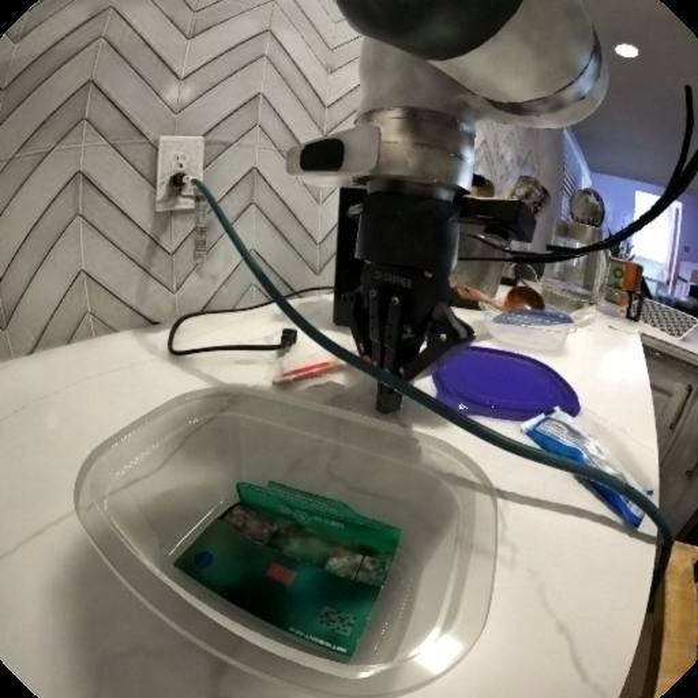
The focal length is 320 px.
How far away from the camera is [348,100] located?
548mm

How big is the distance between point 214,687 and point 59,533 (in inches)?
5.06

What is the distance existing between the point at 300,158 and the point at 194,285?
0.38 metres

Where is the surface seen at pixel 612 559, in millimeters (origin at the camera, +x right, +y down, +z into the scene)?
(158, 127, 117)

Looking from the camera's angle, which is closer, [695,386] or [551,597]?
[551,597]

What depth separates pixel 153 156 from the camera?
0.36 metres

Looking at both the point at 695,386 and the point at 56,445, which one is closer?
the point at 56,445

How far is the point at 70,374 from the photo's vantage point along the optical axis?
0.931 ft

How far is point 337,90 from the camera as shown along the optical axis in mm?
522

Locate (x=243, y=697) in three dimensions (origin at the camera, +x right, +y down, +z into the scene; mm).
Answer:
(-41, 135, 67)

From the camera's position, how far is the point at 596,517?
0.15 metres

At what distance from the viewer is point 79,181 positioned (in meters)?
0.30

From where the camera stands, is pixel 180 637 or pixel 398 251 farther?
pixel 398 251

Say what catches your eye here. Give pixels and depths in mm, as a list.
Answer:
- dark teal power cable (571,465): 159 mm

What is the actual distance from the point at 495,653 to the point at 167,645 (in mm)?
143

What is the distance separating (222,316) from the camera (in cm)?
50.9

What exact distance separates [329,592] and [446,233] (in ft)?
0.70

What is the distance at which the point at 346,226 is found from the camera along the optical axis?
424 mm
